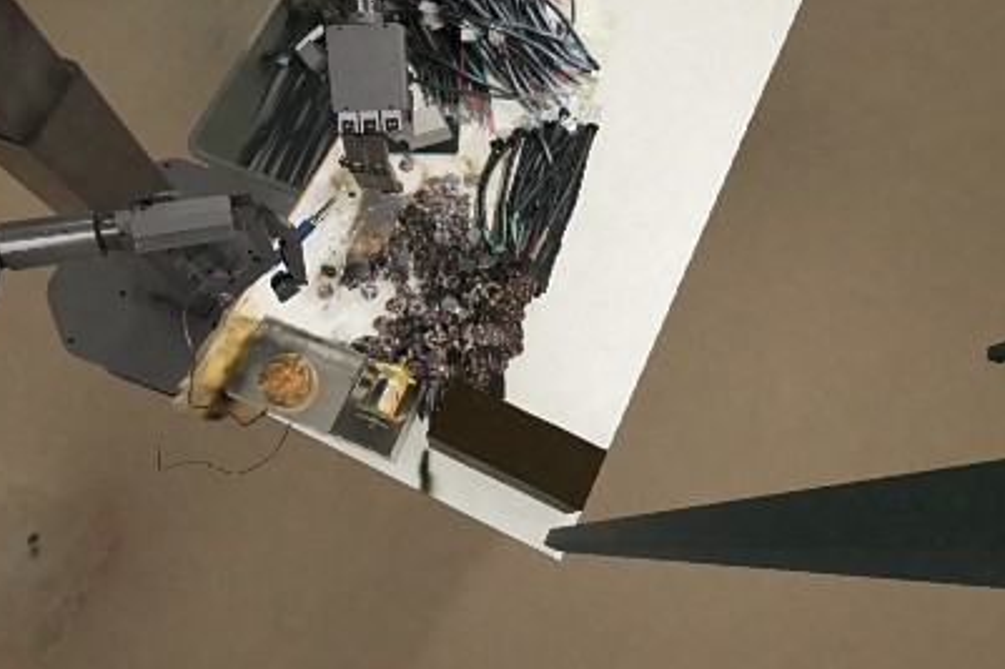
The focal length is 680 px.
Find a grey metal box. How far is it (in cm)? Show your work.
Pixel: (364, 409)
Endpoints: (245, 350), (415, 416)
Apparent size = sqrt((415 - 245)^2 + (416 - 350)^2) = 182 px
Actual size: about 23.9 cm
Depth = focal length * actual size / apparent size = 680 * 23.9 / 182 = 89.3 cm
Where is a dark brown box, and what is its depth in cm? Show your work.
Pixel: (502, 442)
Endpoints: (438, 410), (593, 485)
Apparent size = sqrt((593 - 438)^2 + (485 - 410)^2) = 172 px
Actual size: about 21.9 cm
Depth = focal length * actual size / apparent size = 680 * 21.9 / 172 = 86.6 cm
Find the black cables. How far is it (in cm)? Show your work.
Pixel: (532, 181)
Endpoints: (483, 172), (578, 199)
Apparent size = sqrt((578 - 483)^2 + (199 - 172)^2) = 99 px
Actual size: about 15.9 cm
Depth = focal length * actual size / apparent size = 680 * 15.9 / 99 = 109.2 cm
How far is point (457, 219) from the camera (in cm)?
107.2
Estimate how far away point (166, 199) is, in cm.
78.5
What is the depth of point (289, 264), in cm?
79.5
